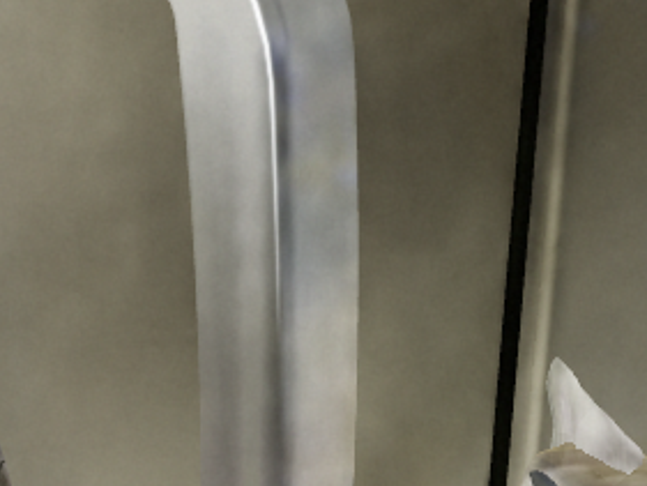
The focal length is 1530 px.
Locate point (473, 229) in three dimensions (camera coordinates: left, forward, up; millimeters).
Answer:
(-18, 189, 2)

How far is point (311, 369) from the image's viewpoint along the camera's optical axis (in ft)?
0.32

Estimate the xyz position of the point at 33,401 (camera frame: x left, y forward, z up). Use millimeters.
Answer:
(24, 126, -13)

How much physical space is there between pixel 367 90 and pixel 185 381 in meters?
0.04

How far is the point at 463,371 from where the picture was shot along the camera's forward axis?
0.20 m

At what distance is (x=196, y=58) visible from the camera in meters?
0.09

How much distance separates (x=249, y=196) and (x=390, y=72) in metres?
0.07

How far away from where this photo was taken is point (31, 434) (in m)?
0.13

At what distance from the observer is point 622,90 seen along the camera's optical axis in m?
0.21

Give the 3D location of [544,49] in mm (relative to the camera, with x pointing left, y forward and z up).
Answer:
(-27, 191, 24)

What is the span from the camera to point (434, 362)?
18.9 cm

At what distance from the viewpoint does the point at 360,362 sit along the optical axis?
0.17m

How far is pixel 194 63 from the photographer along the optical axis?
0.302 ft

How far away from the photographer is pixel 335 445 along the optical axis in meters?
0.10
